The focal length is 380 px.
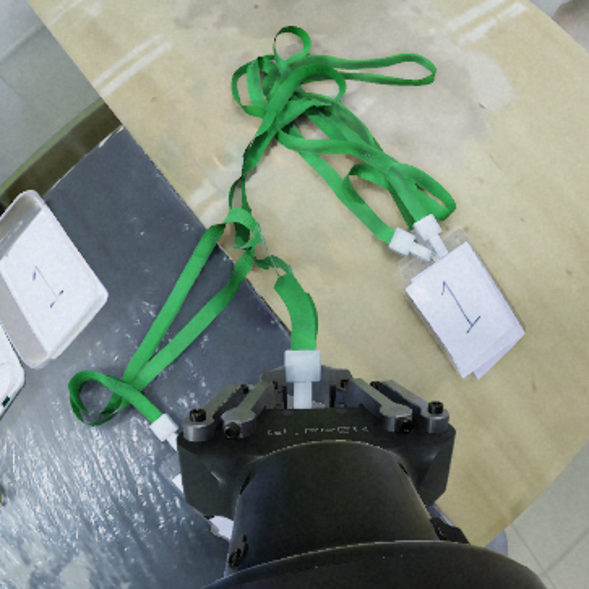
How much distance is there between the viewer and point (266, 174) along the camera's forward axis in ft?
1.17

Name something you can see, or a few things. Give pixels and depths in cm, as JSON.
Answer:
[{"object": "white badge", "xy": [450, 296], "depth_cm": 32.4}]

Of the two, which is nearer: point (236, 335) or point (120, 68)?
point (236, 335)

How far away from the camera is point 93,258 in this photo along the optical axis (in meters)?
0.35

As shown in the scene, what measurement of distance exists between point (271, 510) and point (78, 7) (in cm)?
70.1

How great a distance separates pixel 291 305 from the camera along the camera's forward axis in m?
0.24

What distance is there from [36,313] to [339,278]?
1.047 ft

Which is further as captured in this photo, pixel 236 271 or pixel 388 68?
pixel 388 68

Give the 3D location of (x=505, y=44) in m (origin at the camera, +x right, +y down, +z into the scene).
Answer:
(0.281, -0.329, 0.375)

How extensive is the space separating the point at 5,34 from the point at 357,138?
84.6 centimetres

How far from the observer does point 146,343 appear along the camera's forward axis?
1.089ft

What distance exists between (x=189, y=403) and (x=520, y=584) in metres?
0.33

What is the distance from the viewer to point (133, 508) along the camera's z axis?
0.31 m

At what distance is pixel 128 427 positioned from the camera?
32.6 centimetres

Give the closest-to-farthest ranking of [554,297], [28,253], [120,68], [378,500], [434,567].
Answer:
1. [434,567]
2. [378,500]
3. [554,297]
4. [28,253]
5. [120,68]

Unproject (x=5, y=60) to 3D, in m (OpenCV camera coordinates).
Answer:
(-0.672, -0.550, 0.591)

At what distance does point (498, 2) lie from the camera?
0.39m

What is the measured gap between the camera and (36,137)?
2.796ft
